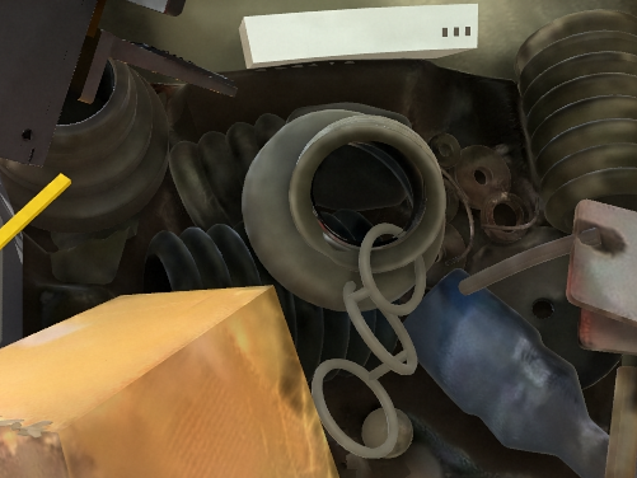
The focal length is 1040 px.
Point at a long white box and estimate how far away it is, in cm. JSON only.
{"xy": [289, 34], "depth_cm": 62.9}
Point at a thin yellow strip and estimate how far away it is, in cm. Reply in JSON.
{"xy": [55, 186], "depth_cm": 55.0}
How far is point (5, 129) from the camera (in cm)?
35.2
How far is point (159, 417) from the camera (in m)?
0.44
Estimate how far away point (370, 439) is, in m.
0.63
